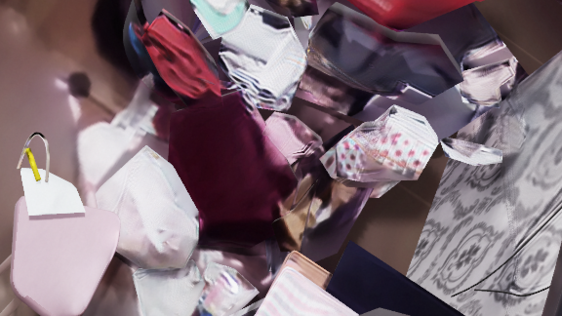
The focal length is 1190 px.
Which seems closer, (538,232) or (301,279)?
(301,279)

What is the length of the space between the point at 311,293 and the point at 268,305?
10.0cm

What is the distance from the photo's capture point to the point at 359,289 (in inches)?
91.81

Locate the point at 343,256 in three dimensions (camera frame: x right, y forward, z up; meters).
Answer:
(0.124, 2.349, -0.195)

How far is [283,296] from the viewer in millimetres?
2242

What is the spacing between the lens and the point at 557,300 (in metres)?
2.310

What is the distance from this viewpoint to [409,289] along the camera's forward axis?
239.0 centimetres

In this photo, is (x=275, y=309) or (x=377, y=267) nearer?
(x=275, y=309)

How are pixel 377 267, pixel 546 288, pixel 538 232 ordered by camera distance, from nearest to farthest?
pixel 377 267 < pixel 546 288 < pixel 538 232

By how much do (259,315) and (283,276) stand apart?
3.96 inches

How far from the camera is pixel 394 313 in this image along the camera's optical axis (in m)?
1.874

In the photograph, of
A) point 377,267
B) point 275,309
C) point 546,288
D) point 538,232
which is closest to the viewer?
point 275,309

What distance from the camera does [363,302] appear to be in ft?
7.618

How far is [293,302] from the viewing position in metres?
2.247

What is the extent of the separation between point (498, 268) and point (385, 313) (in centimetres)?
101.1

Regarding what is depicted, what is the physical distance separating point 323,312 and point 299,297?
56 millimetres

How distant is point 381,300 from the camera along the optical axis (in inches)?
92.28

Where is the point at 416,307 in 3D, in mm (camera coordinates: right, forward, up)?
(269, 2377, -299)

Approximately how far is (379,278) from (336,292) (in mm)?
110

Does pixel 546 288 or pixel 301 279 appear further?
pixel 546 288

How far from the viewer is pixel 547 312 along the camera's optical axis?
231.6 cm

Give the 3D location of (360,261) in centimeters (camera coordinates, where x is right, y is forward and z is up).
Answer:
(15.8, 236.3, -20.6)

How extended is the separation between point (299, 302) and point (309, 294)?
32 millimetres
